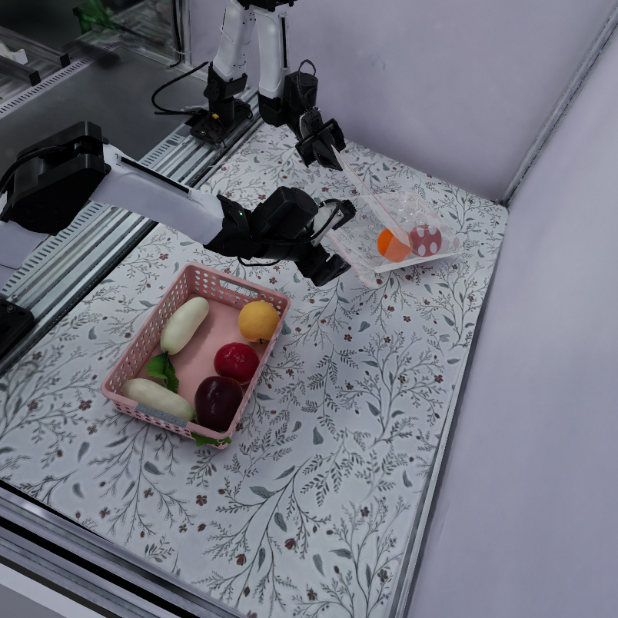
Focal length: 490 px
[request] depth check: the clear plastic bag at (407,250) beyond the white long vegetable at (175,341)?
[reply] yep
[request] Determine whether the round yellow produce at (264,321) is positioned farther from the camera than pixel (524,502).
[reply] yep
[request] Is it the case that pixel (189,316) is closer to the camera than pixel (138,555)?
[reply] nope
